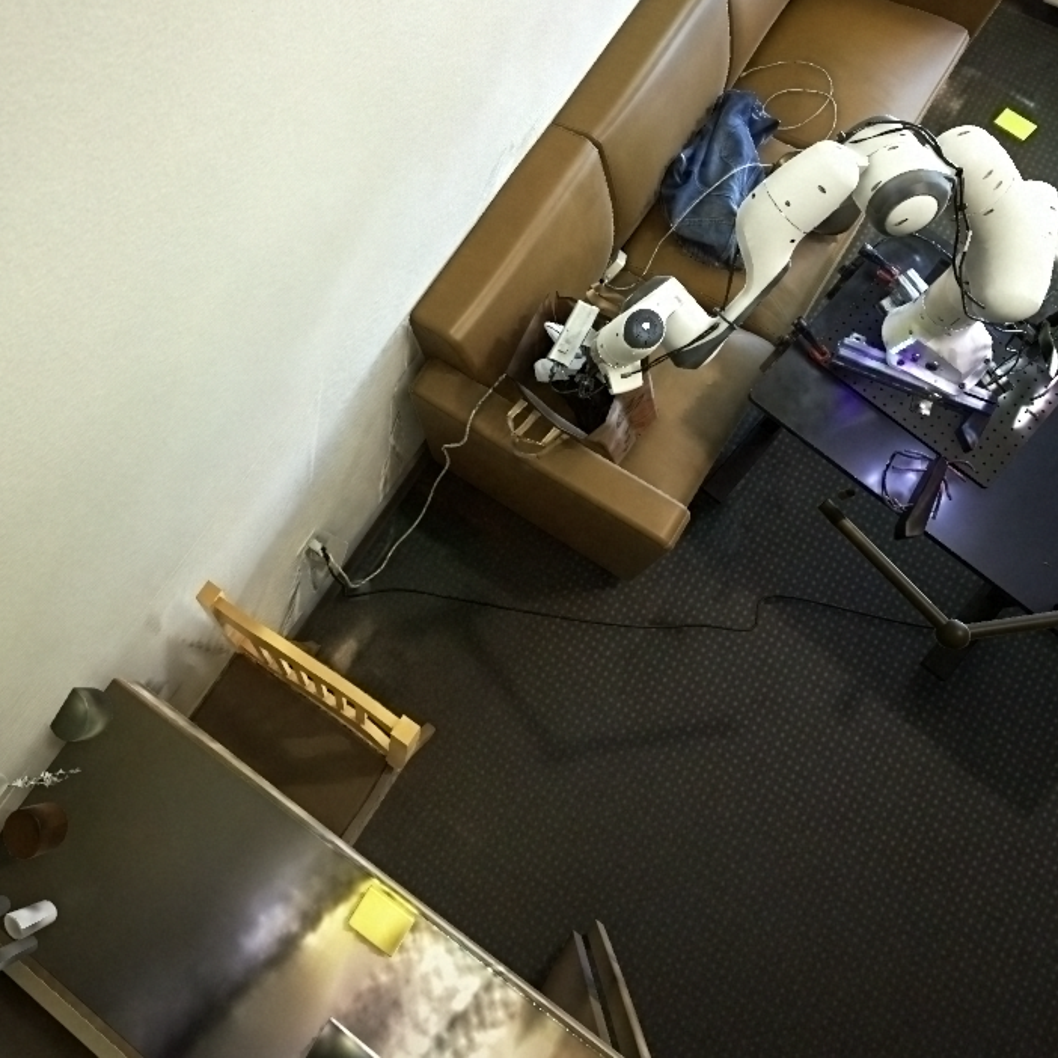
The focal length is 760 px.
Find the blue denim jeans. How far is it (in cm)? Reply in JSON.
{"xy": [719, 157], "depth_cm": 203.7}
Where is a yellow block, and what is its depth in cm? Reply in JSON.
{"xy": [392, 930], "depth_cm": 124.3}
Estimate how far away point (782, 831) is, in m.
2.144
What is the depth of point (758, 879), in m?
2.117
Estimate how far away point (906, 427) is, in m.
1.644
